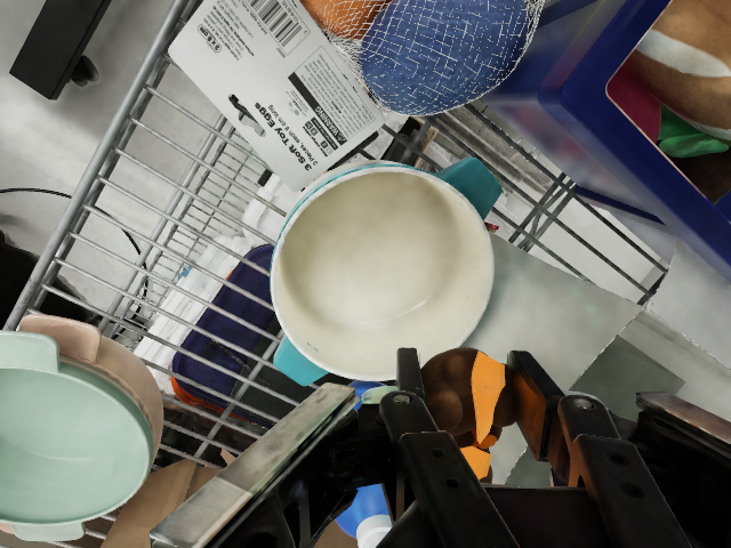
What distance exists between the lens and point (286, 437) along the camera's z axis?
3.75 inches

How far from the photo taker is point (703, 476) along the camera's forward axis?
105 millimetres

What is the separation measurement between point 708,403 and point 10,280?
43.71 inches

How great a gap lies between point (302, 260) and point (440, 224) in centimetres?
9.5

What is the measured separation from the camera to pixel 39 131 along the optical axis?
87.8 cm

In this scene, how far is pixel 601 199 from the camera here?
10.28 inches

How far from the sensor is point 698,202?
0.522ft

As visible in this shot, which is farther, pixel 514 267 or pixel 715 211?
pixel 514 267

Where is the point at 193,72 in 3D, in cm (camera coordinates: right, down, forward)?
(-9.5, -11.1, 23.8)

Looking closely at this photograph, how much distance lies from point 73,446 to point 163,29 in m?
0.26

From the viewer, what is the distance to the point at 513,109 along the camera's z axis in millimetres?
224

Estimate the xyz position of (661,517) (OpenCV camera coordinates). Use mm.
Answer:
(50, 41, 73)

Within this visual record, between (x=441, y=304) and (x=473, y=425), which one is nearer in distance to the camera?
(x=473, y=425)

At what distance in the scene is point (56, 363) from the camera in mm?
213

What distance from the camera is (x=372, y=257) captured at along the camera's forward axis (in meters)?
0.29

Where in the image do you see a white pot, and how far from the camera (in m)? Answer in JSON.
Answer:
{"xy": [344, 299], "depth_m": 0.299}

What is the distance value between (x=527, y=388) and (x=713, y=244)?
3.93 inches
